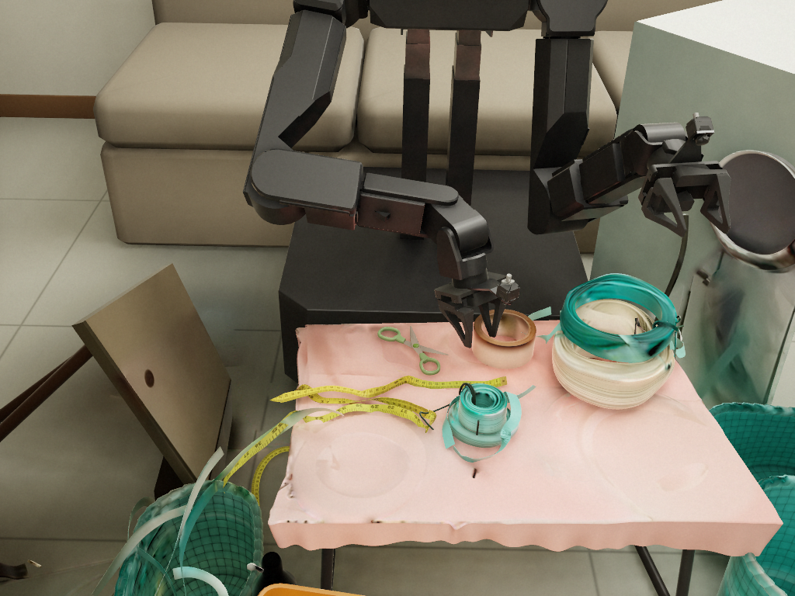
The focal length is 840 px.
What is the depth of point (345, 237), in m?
1.78
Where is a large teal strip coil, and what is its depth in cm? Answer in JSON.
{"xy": [625, 285], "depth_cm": 136.3}
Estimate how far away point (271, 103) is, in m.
1.32
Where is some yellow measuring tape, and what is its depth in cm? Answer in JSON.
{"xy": [428, 384], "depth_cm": 131.7}
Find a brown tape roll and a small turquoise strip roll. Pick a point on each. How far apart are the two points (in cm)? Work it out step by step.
Brown tape roll: at (509, 326), depth ≈ 141.2 cm
Small turquoise strip roll: at (483, 427), depth ≈ 119.0 cm
Difference across the image ≈ 15.2 cm
Depth difference = 141.2 - 119.0 = 22.2 cm
Distance = √(difference across the image² + depth difference²) = √(15.2² + 22.2²) = 26.9 cm
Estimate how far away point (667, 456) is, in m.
1.20
